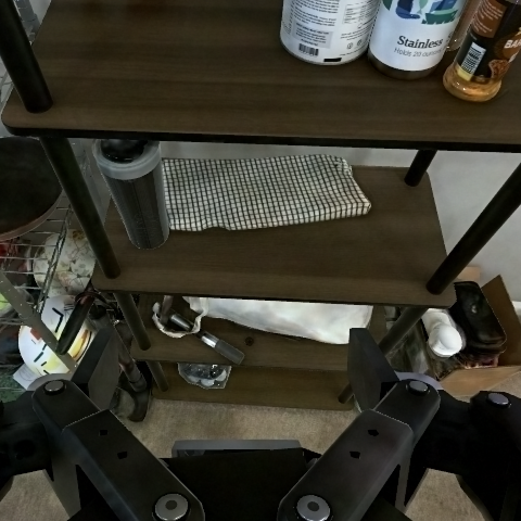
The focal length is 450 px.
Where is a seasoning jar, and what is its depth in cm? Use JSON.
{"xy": [492, 18], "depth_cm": 39.9}
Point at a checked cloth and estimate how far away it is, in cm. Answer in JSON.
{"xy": [321, 182], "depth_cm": 84.4}
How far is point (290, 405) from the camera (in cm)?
133.3
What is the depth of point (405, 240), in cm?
79.3
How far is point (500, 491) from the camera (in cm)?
11.9
